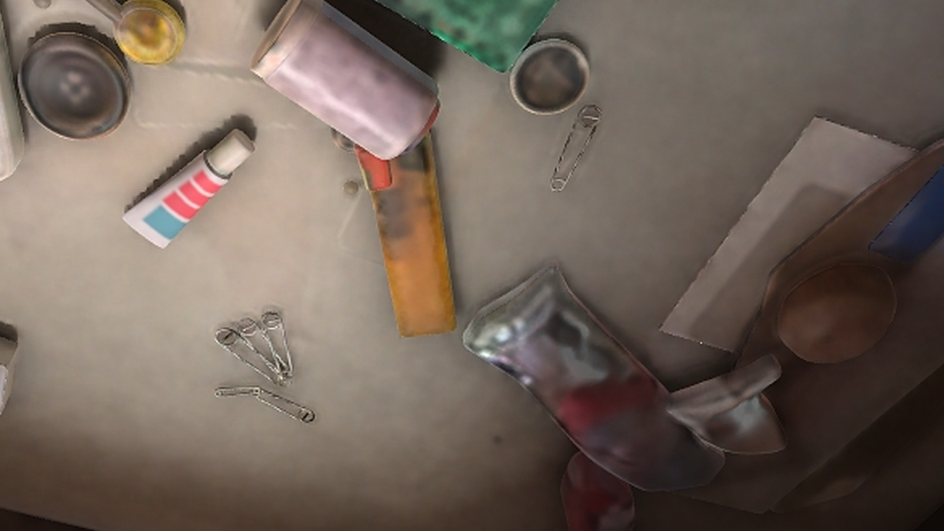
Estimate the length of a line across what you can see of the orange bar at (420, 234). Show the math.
Real size ≈ 2.0 cm
Opposite edges: (381, 242), (443, 231)
Size in the image = sqrt((443 - 381)^2 + (242 - 231)^2) = 63 px
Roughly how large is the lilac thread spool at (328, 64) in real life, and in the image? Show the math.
Real size ≈ 5.1 cm
Opposite edges: (272, 22), (424, 136)
Size in the image = sqrt((424 - 272)^2 + (136 - 22)^2) = 190 px
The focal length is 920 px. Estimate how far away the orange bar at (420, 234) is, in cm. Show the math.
Distance = focal length * real size / size in the image = 920 * 2.0 / 63 = 29.2 cm
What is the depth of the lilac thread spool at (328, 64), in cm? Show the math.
Distance = focal length * real size / size in the image = 920 * 5.1 / 190 = 24.7 cm
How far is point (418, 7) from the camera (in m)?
0.247
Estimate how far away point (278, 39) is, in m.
0.235
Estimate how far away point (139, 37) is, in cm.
25.8
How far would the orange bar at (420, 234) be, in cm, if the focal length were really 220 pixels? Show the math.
Distance = focal length * real size / size in the image = 220 * 2.0 / 63 = 7.0 cm
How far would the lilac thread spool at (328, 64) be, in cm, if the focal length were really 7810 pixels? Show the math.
Distance = focal length * real size / size in the image = 7810 * 5.1 / 190 = 209.6 cm
